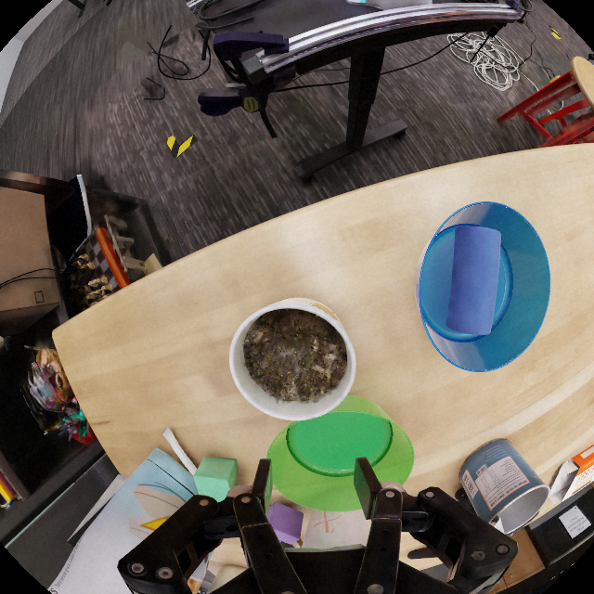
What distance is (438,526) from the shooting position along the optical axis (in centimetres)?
7.8

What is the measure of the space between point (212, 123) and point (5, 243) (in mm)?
1113

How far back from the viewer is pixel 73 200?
0.625 m

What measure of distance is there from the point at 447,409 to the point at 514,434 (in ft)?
0.383

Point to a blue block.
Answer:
(480,280)

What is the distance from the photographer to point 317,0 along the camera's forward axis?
0.755 ft

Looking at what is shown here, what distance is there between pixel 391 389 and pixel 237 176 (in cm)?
119.0

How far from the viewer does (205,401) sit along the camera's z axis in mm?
235

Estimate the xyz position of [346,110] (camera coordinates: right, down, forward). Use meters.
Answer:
(0.236, -0.886, 1.033)

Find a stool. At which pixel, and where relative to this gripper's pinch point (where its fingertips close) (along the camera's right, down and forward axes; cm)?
[519, 108], offset (106.1, -101.5, 57.7)

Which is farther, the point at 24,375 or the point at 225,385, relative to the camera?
the point at 24,375

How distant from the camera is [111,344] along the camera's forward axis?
0.244m

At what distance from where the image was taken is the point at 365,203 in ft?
0.636

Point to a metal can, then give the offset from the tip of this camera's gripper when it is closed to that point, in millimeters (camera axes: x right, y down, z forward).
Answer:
(503, 471), offset (187, 60, 19)

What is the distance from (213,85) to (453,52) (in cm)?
140.0

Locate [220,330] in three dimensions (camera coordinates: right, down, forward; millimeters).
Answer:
(-66, 29, 223)

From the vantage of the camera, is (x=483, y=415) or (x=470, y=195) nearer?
(x=470, y=195)

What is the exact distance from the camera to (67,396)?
0.440m

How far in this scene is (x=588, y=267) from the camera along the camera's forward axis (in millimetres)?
165

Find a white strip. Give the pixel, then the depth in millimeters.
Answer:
(166,434), 245 millimeters

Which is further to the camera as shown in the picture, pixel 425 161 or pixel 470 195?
pixel 425 161

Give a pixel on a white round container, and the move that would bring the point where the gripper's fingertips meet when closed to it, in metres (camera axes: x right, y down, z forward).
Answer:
(257,399), offset (-0.037, -0.035, 0.032)
